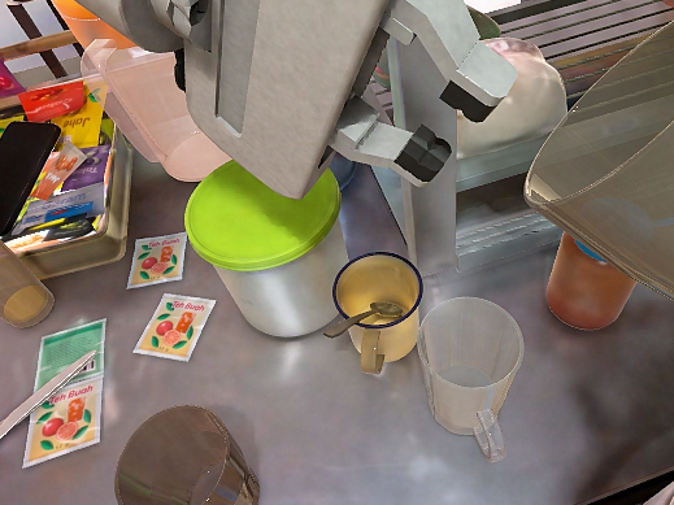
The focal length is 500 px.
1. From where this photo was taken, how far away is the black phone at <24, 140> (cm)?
67.2
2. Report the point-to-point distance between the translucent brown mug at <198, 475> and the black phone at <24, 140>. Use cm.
50.3
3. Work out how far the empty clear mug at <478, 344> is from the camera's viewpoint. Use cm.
43.3
